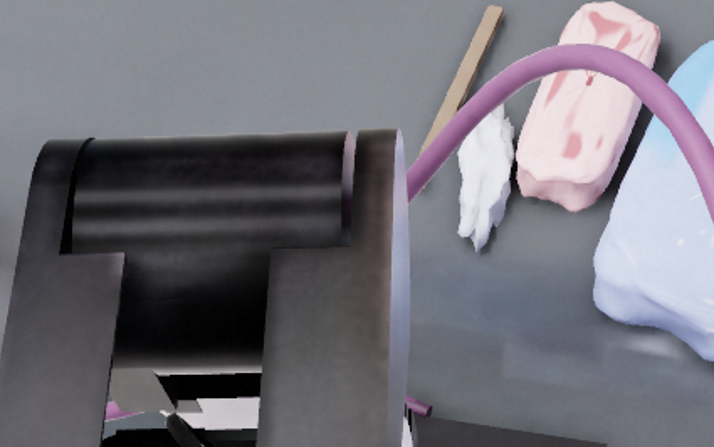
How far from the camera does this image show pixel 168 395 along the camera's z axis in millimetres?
490

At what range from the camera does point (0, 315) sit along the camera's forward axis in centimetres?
97.1

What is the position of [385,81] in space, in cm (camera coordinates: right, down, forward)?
(1.7, -8.2, 106.1)

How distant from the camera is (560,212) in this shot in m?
0.983

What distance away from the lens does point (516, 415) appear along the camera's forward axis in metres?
0.898

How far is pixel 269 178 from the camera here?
0.453 meters

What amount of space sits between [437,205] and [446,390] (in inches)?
4.85

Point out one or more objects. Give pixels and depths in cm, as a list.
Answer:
- wooden stick (449, 110): 103.0 cm

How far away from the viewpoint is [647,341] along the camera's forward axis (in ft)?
3.020

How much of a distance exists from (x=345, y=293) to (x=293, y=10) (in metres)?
0.693

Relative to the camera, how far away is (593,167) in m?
0.970

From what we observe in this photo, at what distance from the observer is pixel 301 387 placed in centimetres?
41.8

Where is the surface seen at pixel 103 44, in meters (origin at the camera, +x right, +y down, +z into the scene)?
(-0.151, -0.107, 1.103)
